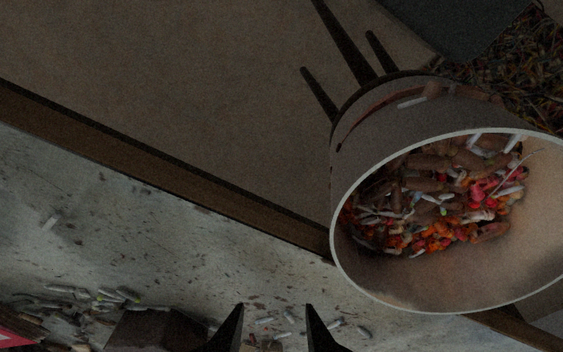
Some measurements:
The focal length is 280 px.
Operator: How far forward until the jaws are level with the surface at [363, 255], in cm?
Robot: About 15.9 cm
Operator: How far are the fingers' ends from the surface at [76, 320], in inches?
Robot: About 12.5 in
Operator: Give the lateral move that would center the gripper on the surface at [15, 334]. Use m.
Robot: Left by 0.302 m
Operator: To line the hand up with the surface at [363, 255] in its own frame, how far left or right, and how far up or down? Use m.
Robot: Right by 0.089 m; down by 0.061 m
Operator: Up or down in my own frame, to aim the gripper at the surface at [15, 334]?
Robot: Down
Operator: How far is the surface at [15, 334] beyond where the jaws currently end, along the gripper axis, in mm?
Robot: About 167 mm
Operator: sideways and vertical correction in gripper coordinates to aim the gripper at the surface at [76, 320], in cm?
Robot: Left by 22.9 cm; down by 14.6 cm
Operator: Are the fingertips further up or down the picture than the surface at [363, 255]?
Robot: Down
